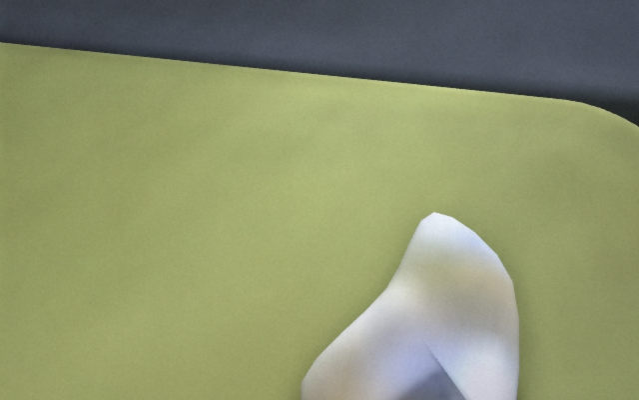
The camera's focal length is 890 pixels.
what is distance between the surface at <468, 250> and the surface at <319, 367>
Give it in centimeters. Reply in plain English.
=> I get 5.3 centimetres.
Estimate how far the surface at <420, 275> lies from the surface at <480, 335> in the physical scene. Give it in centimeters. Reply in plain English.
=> Somewhere around 2.4 centimetres.
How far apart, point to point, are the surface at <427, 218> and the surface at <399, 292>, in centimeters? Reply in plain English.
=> Roughly 3.0 centimetres.
